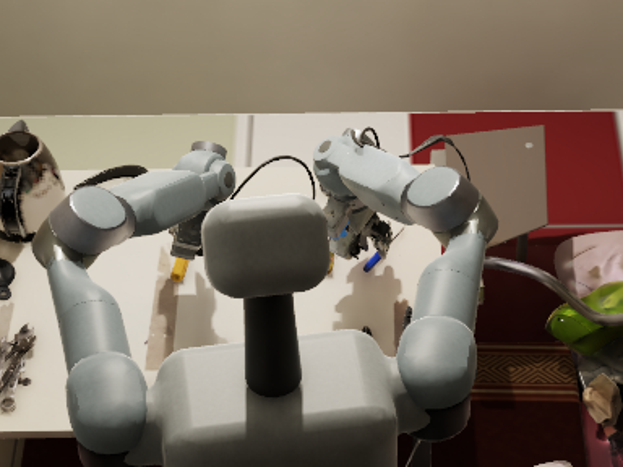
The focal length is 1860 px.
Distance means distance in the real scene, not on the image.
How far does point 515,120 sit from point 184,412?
6.149 feet

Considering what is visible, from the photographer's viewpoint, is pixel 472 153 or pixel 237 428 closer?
pixel 237 428

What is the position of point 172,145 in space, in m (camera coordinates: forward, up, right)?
(4.037, 0.191, -0.300)

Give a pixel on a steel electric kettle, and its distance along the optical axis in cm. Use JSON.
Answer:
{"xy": [15, 182], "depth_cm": 322.5}

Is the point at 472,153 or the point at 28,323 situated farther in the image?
the point at 472,153

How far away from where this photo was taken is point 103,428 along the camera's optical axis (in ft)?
7.744

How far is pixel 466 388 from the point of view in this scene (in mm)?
2418

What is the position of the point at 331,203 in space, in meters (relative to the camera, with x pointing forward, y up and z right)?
(3.066, 0.049, 0.033)

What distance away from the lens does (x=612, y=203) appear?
12.679 ft

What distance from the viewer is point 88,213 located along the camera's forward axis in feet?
8.558

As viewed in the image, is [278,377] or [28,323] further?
[28,323]

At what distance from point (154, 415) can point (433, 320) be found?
1.288ft

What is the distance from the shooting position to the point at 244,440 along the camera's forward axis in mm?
2334

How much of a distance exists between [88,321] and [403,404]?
438mm

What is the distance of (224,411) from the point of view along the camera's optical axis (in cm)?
235.6

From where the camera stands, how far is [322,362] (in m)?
2.413

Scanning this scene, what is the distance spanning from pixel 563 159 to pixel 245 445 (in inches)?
70.85

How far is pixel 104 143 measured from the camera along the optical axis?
13.275 feet
